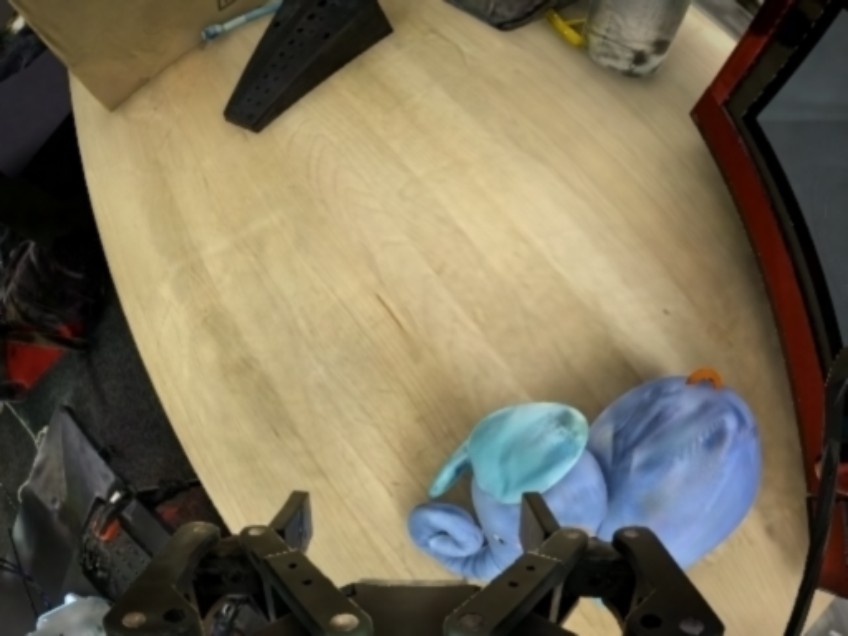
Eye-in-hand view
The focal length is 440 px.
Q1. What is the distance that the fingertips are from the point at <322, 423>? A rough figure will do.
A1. Around 18 centimeters

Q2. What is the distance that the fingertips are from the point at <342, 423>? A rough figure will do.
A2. Around 18 centimeters

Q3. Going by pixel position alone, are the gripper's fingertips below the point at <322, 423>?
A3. Yes

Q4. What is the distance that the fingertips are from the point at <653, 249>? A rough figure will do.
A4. Around 31 centimeters

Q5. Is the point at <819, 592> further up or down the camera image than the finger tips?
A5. Down

